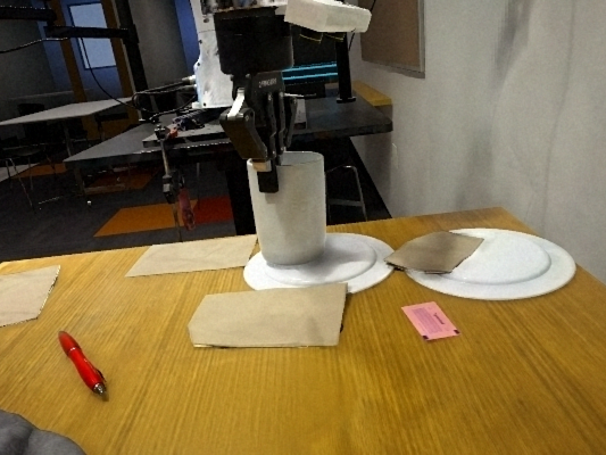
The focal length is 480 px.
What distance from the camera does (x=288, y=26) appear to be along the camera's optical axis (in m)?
0.46

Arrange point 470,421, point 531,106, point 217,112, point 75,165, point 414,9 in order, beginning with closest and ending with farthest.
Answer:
point 470,421 < point 75,165 < point 531,106 < point 217,112 < point 414,9

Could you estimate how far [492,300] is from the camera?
0.47 m

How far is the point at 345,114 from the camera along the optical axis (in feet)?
3.28

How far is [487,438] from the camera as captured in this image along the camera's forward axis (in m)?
0.31

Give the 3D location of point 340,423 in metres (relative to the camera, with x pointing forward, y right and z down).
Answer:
(0.340, 0.027, 0.140)

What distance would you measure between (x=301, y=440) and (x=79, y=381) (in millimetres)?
218

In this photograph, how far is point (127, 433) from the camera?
1.170ft

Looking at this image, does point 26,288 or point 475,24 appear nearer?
point 26,288

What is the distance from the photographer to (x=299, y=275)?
54.3cm

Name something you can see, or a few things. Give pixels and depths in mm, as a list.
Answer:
- white mug [303, 215]: 540 mm
- red pen [80, 360]: 434 mm
- white round plate [363, 259]: 563 mm
- beige napkin [21, 304]: 583 mm

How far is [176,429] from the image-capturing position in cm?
35.5

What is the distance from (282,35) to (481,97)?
88.9cm

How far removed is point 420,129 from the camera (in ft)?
6.27

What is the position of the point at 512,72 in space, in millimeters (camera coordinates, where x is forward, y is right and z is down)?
(999, 443, -329)

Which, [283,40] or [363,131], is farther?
[363,131]

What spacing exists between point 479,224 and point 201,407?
451mm

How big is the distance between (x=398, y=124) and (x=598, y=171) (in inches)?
66.88
